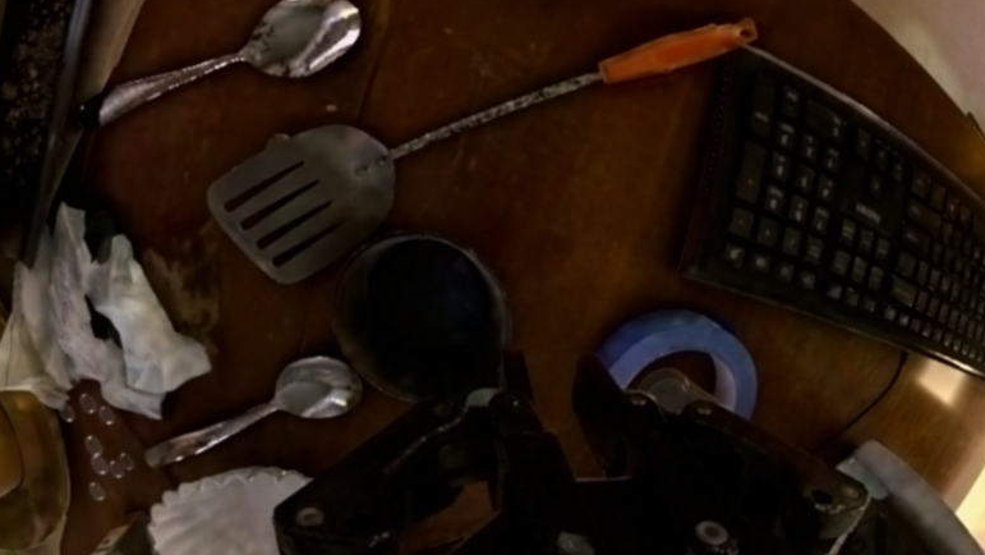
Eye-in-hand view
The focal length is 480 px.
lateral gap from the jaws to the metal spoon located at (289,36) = left 12.4cm
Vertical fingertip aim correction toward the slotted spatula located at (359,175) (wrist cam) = up
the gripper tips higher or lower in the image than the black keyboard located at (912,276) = lower
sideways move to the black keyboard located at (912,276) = right 28.3cm
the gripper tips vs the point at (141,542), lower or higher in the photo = higher
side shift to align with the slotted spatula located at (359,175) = left 8.4cm
